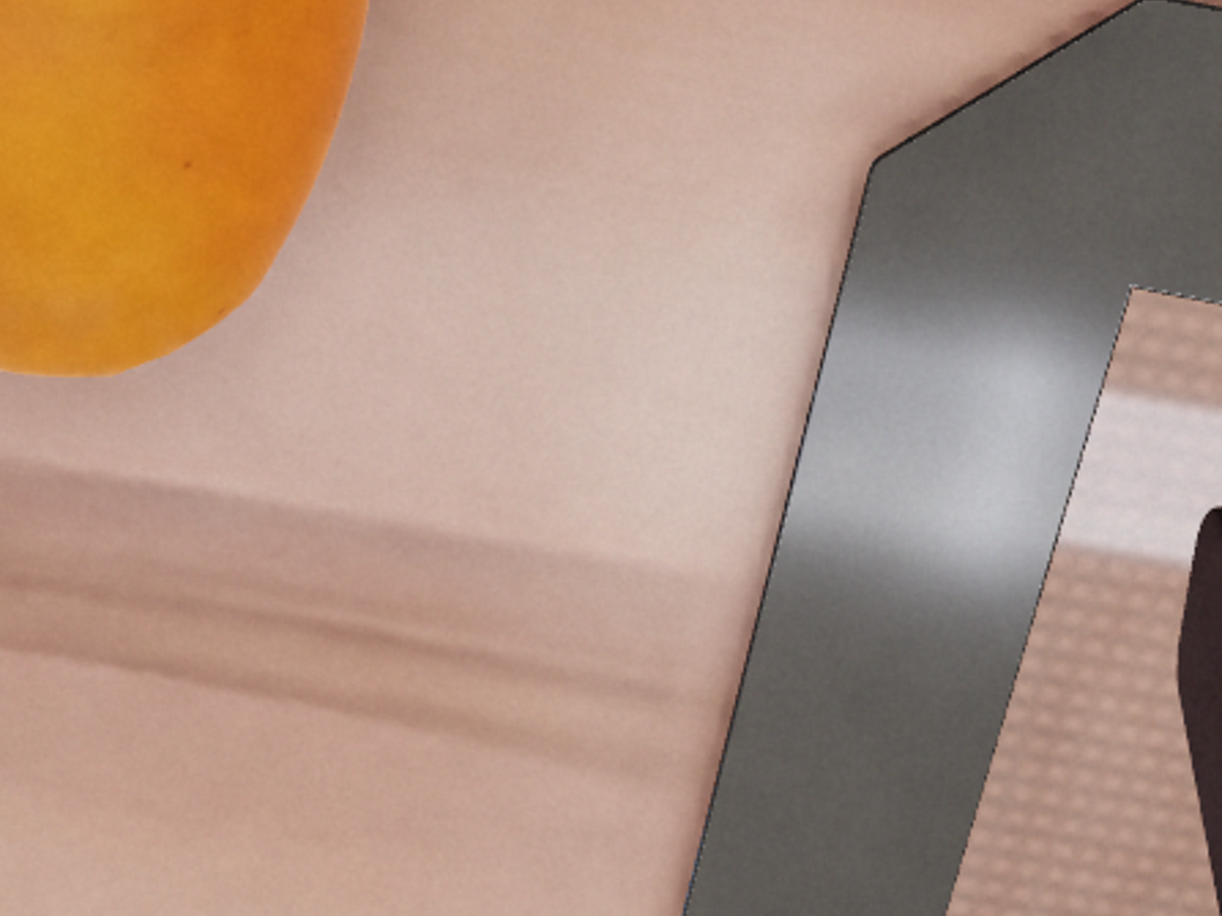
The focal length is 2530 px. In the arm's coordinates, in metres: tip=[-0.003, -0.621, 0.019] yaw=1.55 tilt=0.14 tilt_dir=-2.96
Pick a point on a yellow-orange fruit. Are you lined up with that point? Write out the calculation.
Yellow-orange fruit: pixel (12, 31)
Going straight down, the gripper lands at: (450, 129)
Offset right in the image ≈ -0.026 m
Offset up in the image ≈ 0.020 m
Image right, in the arm's axes = (cos(yaw), sin(yaw)) = (cos(1.55), sin(1.55)) = (0.021, 1.000)
Image up, in the arm's axes = (-sin(yaw), cos(yaw)) = (-1.000, 0.021)
Move = offset right × image right + offset up × image up = -0.026 × (0.021, 1.000) + 0.020 × (-1.000, 0.021) = (-0.021, -0.026) m
New position = tip + move = (-0.003, -0.621) + (-0.021, -0.026) = (-0.024, -0.647) m
Distance to move = √((-0.021)² + (-0.026)²) = 0.033 m
Lined up (within 0.02 m)? 0.033 ≥ 0.02, so no
